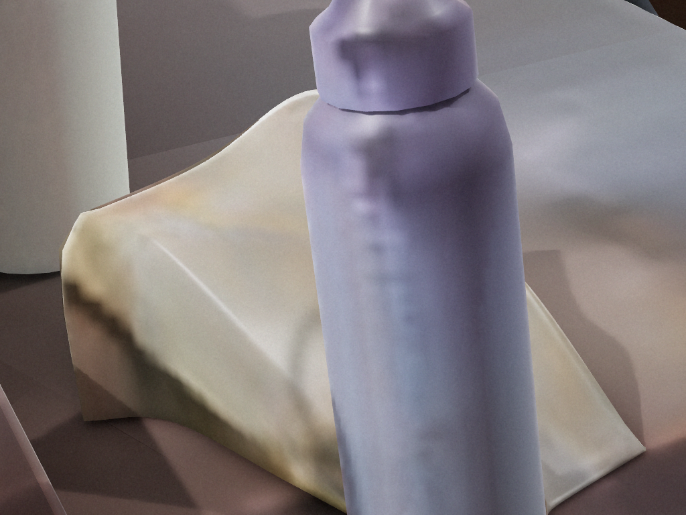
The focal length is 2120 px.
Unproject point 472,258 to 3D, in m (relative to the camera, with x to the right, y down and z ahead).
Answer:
(0.028, 0.000, 0.454)

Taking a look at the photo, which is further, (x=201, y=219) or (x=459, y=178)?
(x=201, y=219)

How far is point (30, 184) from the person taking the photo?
0.701 metres

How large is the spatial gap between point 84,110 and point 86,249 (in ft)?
0.379

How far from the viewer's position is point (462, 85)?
17.65 inches

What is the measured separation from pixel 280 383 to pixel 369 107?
0.451 ft

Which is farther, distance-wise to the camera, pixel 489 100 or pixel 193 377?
pixel 193 377

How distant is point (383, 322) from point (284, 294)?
0.386ft

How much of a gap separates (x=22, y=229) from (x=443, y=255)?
0.945 feet

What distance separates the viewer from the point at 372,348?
46.3 cm

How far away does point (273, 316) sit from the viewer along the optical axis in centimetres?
57.1

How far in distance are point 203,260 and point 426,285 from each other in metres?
0.144

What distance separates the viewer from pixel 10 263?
28.22 inches

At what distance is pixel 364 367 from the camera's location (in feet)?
1.530

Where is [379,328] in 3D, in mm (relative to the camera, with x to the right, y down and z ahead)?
(8, 15, 460)

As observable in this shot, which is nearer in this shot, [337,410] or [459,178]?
[459,178]

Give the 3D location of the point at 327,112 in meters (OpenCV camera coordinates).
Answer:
(-0.003, -0.031, 0.454)

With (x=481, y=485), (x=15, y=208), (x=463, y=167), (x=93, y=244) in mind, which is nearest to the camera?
(x=463, y=167)

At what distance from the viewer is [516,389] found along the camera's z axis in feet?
1.555

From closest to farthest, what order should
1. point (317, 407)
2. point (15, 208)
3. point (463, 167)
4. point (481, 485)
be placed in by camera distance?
point (463, 167) < point (481, 485) < point (317, 407) < point (15, 208)

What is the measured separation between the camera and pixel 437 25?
441 millimetres

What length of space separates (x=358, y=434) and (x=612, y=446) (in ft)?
0.351

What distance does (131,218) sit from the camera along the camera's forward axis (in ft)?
1.941
